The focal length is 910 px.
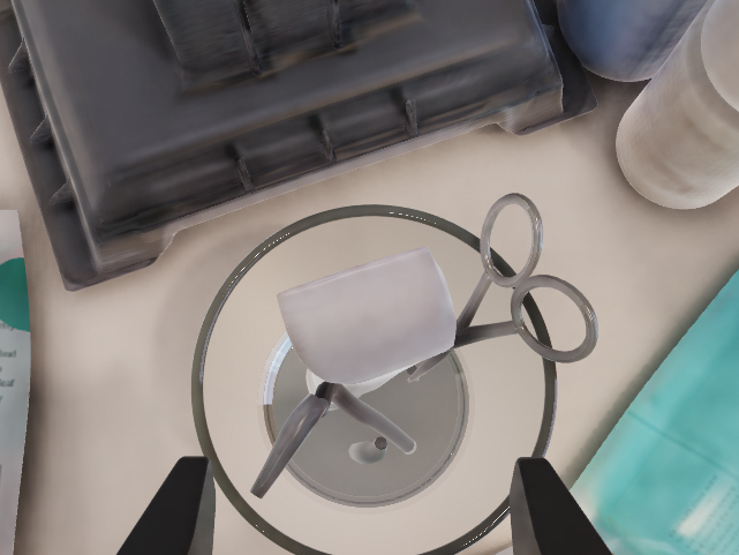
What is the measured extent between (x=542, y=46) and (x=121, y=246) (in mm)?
135

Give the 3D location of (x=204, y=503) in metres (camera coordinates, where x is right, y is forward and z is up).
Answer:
(-0.022, 0.121, -0.030)

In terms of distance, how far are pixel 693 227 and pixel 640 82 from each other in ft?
0.172

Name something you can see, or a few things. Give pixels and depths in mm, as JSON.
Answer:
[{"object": "dark grey organizer", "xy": [316, 57], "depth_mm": 250}, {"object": "small scissors", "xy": [465, 332], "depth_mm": 211}]

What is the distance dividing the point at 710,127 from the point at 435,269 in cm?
10.6

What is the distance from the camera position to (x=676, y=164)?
26.7 centimetres

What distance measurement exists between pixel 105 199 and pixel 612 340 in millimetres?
162

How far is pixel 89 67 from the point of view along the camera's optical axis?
0.247 m

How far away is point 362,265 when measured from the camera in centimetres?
16.5

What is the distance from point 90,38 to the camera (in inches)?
9.77

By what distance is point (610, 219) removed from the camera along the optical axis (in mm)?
300

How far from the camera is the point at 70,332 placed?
0.950 ft

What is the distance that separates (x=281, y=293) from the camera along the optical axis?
6.40 inches

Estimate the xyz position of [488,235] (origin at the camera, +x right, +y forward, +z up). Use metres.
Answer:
(0.025, 0.195, 0.009)

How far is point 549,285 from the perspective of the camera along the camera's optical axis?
181mm

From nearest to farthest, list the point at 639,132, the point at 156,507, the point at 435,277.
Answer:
the point at 156,507, the point at 435,277, the point at 639,132

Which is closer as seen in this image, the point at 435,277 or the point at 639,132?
the point at 435,277

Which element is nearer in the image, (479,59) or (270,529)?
(270,529)
